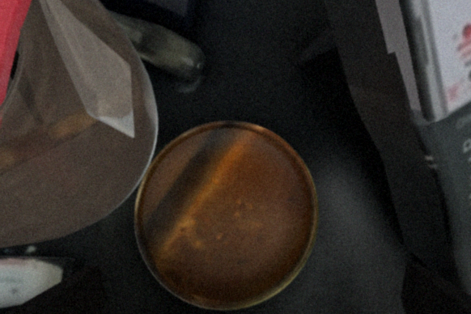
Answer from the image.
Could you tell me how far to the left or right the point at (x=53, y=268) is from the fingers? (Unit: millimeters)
Left: 80 millimetres
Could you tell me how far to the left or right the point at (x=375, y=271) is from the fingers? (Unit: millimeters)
Right: 52 millimetres
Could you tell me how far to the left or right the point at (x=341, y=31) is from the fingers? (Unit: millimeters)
Right: 25 millimetres
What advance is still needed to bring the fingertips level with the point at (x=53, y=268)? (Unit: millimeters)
~24 millimetres
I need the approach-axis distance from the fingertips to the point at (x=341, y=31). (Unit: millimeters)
~16 millimetres
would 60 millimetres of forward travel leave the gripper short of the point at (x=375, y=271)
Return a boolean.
False
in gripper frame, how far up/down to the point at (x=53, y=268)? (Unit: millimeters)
Down: 17 millimetres
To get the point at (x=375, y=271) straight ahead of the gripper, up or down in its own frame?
Down
